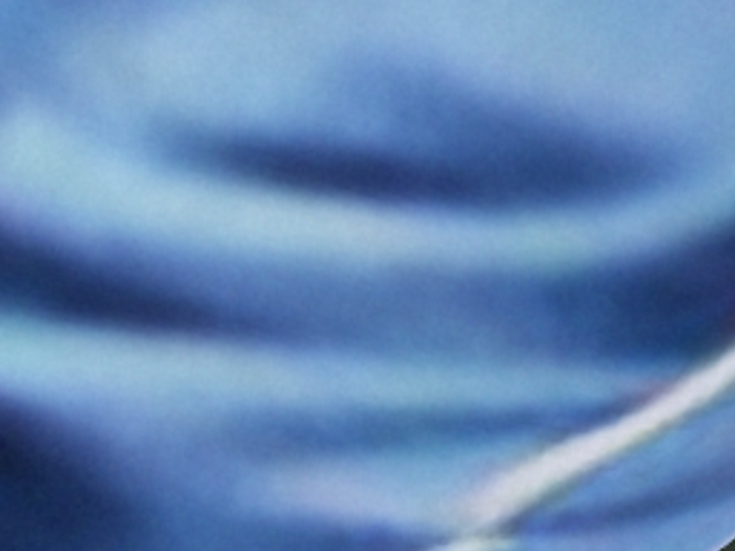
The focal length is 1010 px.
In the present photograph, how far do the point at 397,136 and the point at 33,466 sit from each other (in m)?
0.055

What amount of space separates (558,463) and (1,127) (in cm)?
6.9

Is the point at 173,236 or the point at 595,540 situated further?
the point at 595,540

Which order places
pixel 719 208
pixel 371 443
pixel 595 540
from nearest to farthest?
pixel 719 208, pixel 371 443, pixel 595 540

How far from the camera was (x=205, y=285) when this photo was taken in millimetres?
99

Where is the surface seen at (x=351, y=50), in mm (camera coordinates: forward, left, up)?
(85, 1, 19)

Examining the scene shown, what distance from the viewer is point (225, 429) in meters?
0.109

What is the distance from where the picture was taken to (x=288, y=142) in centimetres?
9.1

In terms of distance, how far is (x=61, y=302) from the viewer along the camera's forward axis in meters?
0.101

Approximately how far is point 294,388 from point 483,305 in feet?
0.075

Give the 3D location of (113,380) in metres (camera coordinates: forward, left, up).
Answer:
(0.105, 0.027, -0.011)

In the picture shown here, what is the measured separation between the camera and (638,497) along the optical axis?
12.6 centimetres

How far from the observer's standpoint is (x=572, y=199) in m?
0.086

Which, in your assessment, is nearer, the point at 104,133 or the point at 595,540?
the point at 104,133

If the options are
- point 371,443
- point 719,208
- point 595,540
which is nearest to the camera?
point 719,208

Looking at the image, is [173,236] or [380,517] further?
[380,517]

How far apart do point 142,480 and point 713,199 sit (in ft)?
0.214

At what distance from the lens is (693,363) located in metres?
0.100

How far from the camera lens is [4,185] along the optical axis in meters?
0.095

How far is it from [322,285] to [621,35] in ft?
0.117

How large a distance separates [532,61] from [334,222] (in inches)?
0.93

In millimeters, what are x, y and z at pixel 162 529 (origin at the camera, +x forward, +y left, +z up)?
(114, 24, -29)

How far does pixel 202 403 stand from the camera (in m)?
0.107
